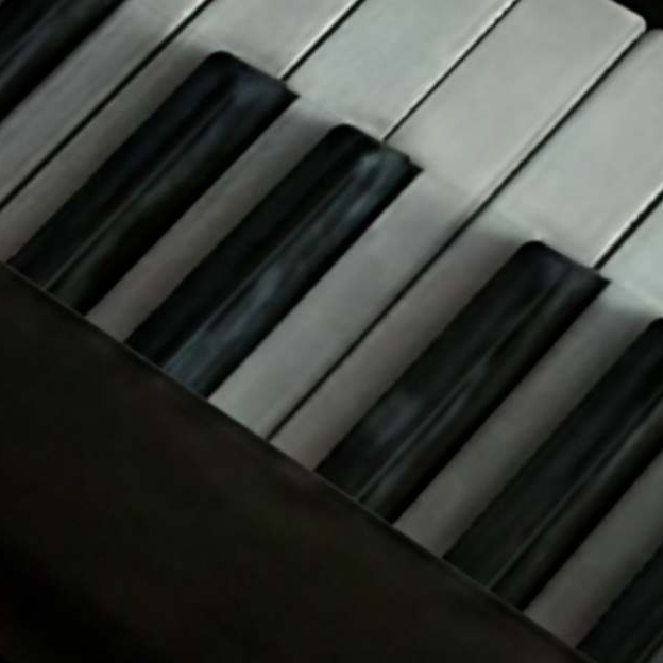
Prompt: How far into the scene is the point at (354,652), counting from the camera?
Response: 33 cm

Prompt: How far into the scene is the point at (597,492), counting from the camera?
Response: 46 cm

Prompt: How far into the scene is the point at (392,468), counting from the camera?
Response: 46 cm

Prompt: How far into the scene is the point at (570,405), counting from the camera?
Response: 47 cm

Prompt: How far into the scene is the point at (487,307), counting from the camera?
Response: 47 cm

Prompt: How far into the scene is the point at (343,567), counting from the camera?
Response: 33 cm

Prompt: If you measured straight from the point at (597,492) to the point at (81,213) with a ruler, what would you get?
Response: 10 cm

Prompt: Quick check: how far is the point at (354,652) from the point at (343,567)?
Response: 1 cm

